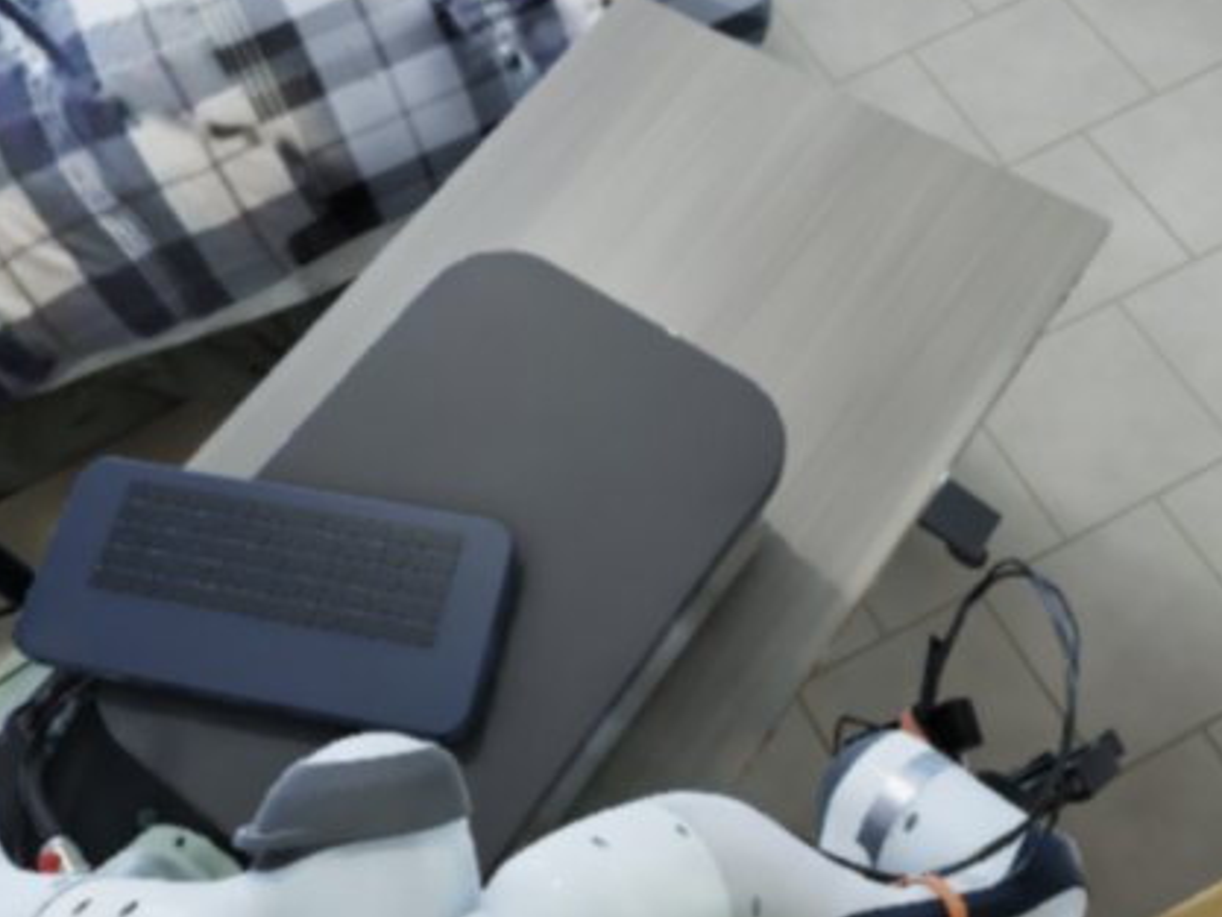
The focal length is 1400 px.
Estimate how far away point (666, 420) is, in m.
1.138
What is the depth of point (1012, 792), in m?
1.068
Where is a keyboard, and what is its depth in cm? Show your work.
Position in the image: (150, 596)
Opposite edges: (243, 705), (286, 486)
Size in pixels = √((286 − 243)² + (705 − 486)²) = 223 px
Physical size ≈ 17.3 cm
Depth = focal length × physical size ÷ size in pixels = 1400 × 17.3 ÷ 223 = 108.6 cm
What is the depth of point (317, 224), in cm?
182.3
